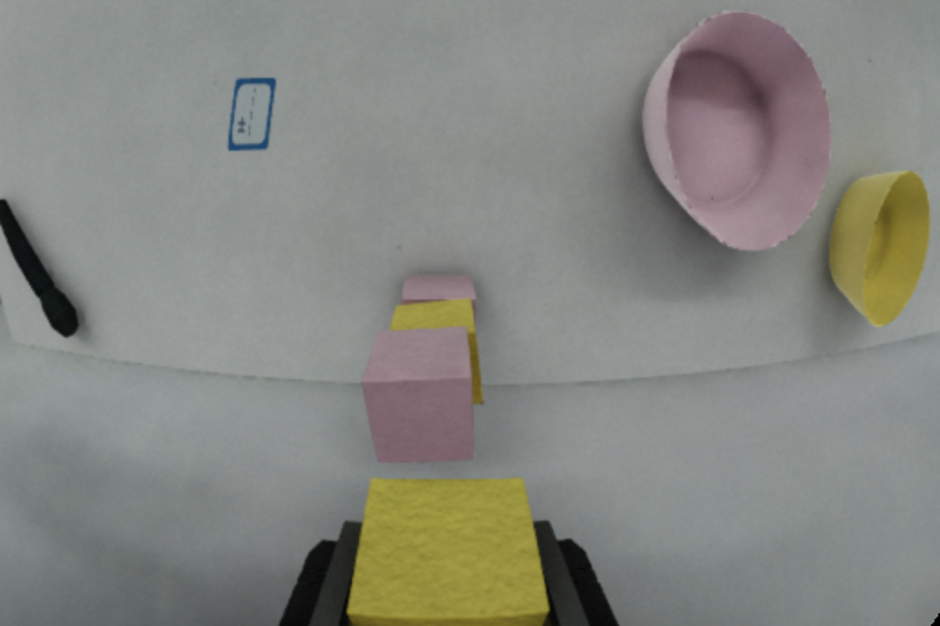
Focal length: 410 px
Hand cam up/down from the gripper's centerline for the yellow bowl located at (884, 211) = up
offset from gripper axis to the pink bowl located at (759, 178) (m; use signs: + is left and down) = (-0.191, -0.114)
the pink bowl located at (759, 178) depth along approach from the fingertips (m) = 0.127
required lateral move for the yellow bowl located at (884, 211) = right
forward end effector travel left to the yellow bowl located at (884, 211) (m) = 0.130
